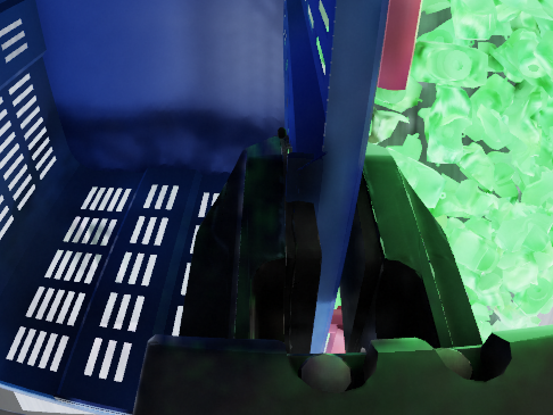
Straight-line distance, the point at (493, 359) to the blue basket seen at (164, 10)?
Estimated: 20.0 cm.
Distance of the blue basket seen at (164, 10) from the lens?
It's roughly 18.3 cm from the lens.
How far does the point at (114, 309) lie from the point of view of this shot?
Approximately 18.4 cm.
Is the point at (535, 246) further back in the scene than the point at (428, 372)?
Yes.
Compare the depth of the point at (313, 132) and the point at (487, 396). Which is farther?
It's the point at (313, 132).
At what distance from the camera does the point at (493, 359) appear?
Approximately 2.8 cm.
